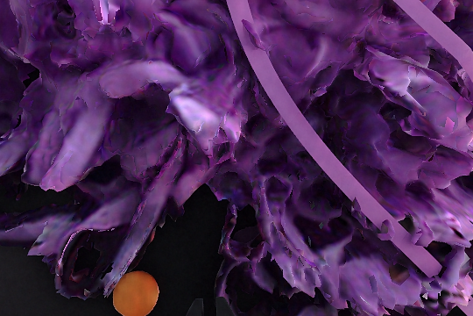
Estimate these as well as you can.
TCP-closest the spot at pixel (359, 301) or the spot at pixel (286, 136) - the spot at pixel (359, 301)
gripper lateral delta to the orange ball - left: 3.7 cm
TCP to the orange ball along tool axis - 2.7 cm
